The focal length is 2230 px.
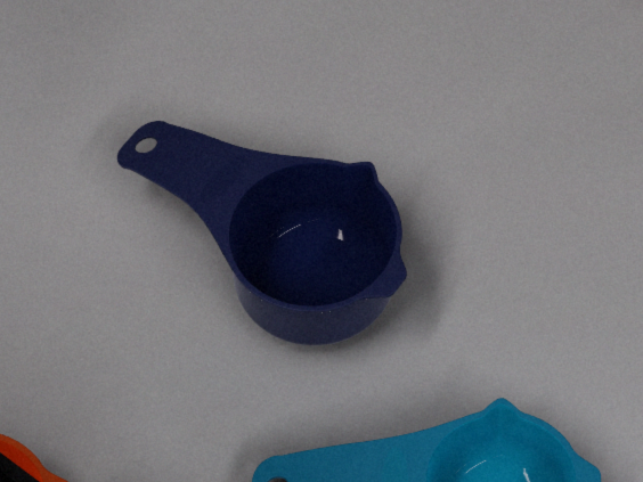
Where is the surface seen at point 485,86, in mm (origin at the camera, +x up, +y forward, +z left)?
(72, 1035, -76)

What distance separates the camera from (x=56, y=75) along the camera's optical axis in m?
1.044

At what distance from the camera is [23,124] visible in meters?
1.030

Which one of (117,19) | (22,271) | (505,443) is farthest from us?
(117,19)

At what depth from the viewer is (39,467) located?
2.947 feet

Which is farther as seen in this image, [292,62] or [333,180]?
[292,62]

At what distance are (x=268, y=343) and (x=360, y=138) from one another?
114 mm

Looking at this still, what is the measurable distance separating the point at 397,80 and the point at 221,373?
0.562 ft

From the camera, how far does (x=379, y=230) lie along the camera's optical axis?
97.7 centimetres

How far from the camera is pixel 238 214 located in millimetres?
956

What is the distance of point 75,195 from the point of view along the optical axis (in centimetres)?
101.0

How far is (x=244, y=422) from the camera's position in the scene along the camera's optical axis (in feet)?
3.113

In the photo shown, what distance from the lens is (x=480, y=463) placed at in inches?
36.66

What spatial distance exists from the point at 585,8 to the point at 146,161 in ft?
0.757

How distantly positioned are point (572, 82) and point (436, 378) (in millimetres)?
168

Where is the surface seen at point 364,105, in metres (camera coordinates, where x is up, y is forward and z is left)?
(0.063, 1.031, -0.020)

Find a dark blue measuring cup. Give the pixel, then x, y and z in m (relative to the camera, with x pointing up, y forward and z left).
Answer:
[308,267], at (-0.012, 0.984, 0.006)

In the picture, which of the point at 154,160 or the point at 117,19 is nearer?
the point at 154,160
